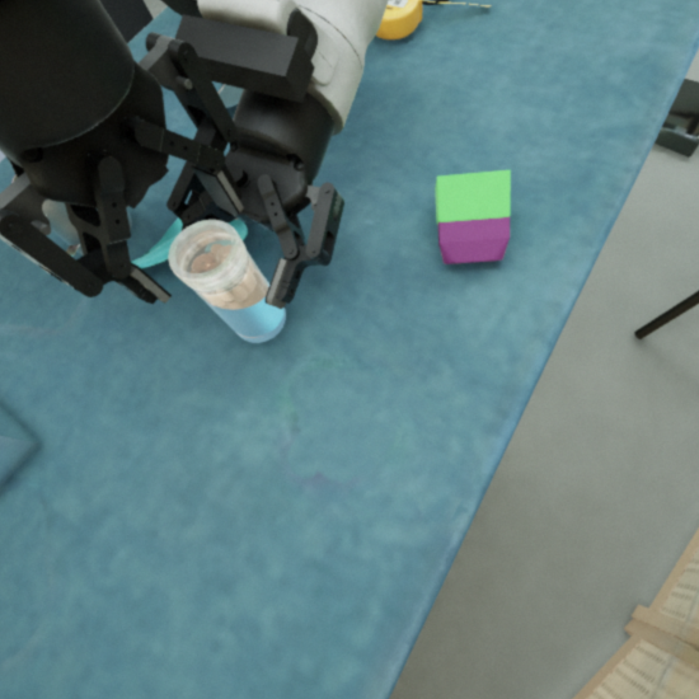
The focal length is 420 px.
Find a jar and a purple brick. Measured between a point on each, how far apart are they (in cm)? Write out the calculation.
Jar: pixel (248, 306), depth ≈ 33.7 cm
Purple brick: pixel (488, 234), depth ≈ 37.1 cm
Offset across the image ≈ 21.5 cm
Depth offset = 37.1 - 33.7 = 3.4 cm
Straight-line distance = √(offset across the image² + depth offset²) = √(21.5² + 3.4²) = 21.8 cm
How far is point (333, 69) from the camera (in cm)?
31.1
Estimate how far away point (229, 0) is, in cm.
25.9
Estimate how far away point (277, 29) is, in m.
0.261
